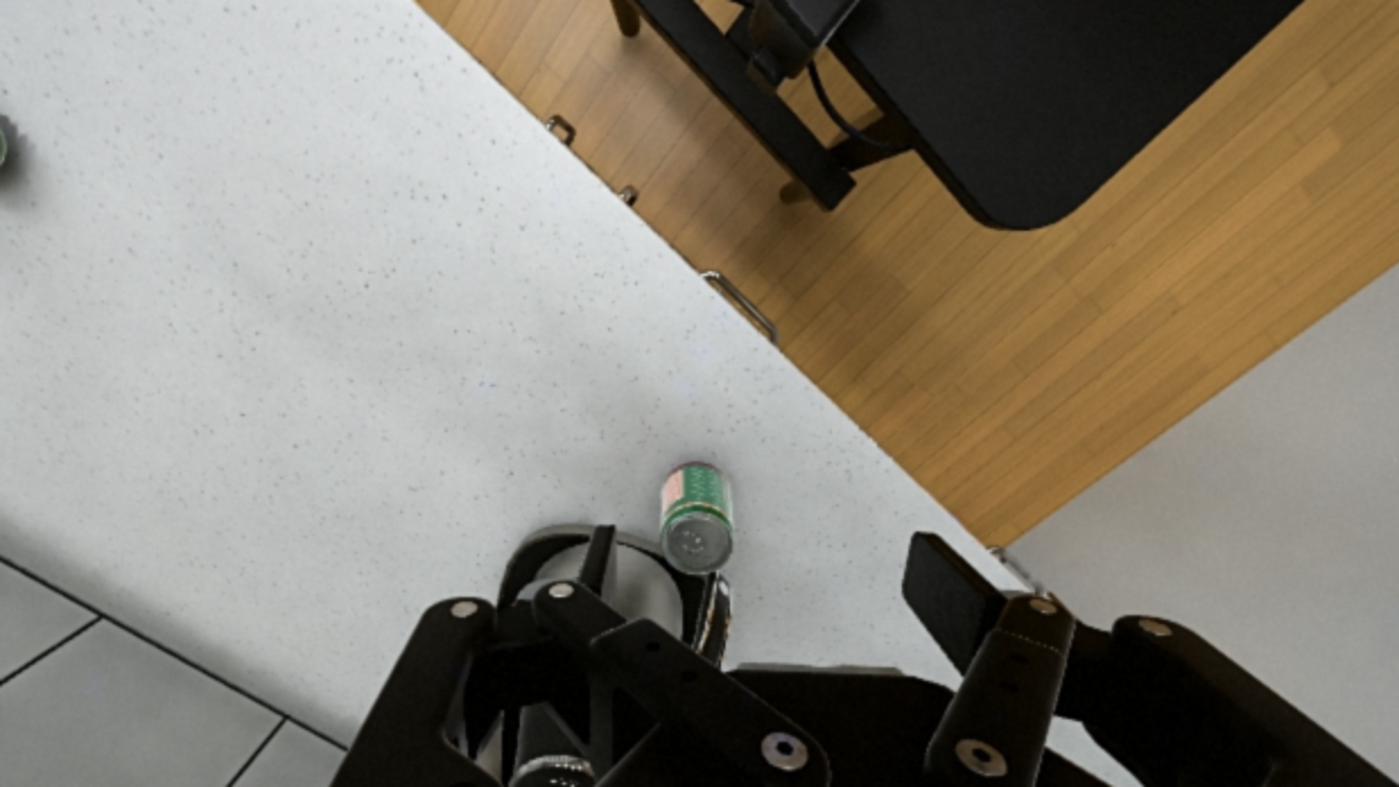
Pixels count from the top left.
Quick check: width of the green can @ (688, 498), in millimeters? 50 mm.
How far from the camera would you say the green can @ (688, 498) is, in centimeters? 39.1 cm.
